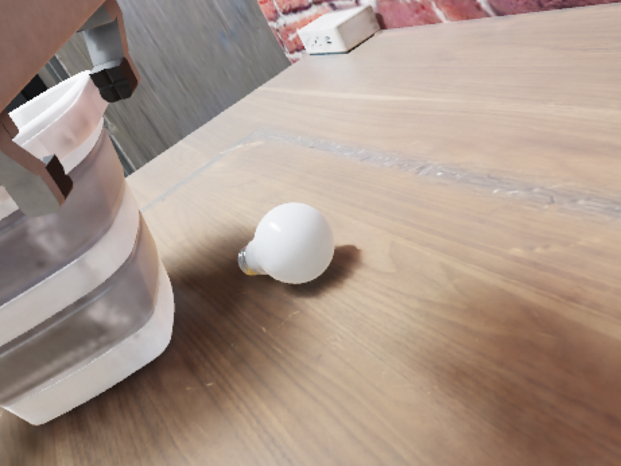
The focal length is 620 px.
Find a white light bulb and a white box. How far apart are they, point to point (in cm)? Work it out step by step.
White light bulb: pixel (283, 233), depth ≈ 43.2 cm
White box: pixel (349, 24), depth ≈ 95.1 cm
Offset across the image ≈ 31.9 cm
Depth offset = 95.1 - 43.2 = 51.9 cm
Distance = √(offset across the image² + depth offset²) = √(31.9² + 51.9²) = 60.9 cm
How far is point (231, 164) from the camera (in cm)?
79.5
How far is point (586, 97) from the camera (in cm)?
48.0
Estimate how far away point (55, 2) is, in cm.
24.5
